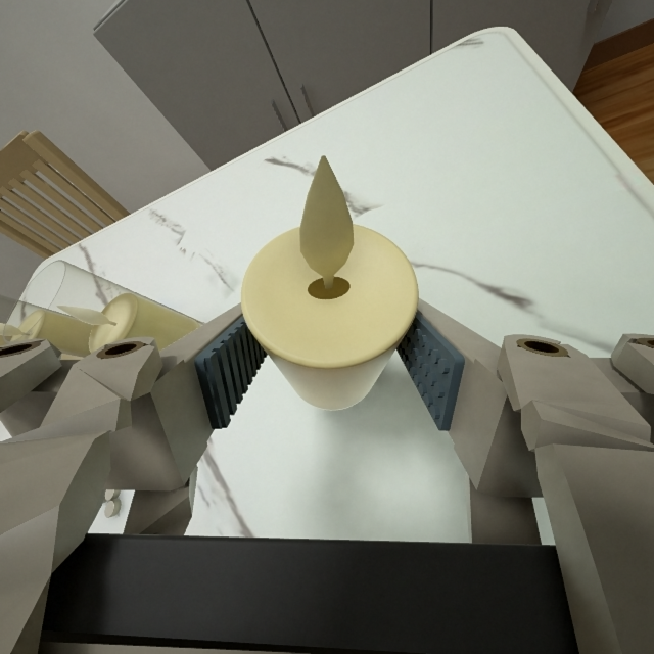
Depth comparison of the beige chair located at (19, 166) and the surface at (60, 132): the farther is the surface at (60, 132).
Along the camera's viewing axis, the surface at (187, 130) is 78.8 centimeters out.
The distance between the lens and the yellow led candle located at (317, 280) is 6.8 centimeters.
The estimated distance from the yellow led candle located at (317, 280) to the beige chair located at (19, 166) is 104.5 centimeters.
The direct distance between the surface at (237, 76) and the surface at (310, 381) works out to 97.6 centimeters.
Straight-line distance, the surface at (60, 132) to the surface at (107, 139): 21.0 centimeters.
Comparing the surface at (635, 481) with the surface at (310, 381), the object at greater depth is the surface at (310, 381).
